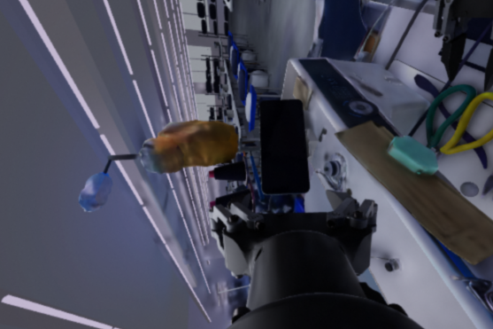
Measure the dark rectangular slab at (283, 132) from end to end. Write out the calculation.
Physical size ≈ 16.1 cm
Edges: (282, 99), (285, 194)
Apparent size = √((285 − 282)² + (194 − 99)²) = 95 px
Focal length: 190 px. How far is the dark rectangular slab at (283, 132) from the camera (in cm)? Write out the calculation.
Depth = focal length × physical size / apparent size = 190 × 16.1 / 95 = 32.2 cm
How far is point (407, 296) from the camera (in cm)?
17.8
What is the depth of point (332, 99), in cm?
30.1
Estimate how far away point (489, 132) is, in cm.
27.3
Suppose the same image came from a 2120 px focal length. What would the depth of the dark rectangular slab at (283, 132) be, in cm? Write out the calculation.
Depth = focal length × physical size / apparent size = 2120 × 16.1 / 95 = 359.3 cm
